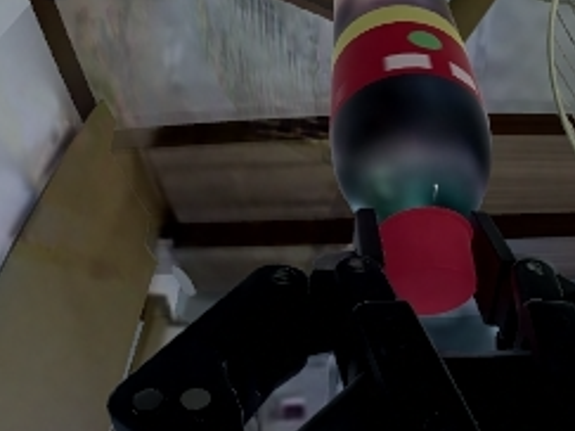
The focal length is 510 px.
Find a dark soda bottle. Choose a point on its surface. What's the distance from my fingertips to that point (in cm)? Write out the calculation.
Where the fingertips would meet: at (419, 234), depth ≈ 16.9 cm
Dark soda bottle: at (436, 114), depth ≈ 16.0 cm
Ahead = object depth - fingertip depth = 16.0 - 16.9 = -0.9 cm
Right of the fingertips ≈ 0.4 cm
Down from the fingertips ≈ -3.9 cm
Straight-line distance = √(ahead² + right² + down²) = √((-0.9)² + 0.4² + (-3.9)²) = 4.0 cm
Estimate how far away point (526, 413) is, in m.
0.080
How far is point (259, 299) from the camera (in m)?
0.109
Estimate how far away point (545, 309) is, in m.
0.098
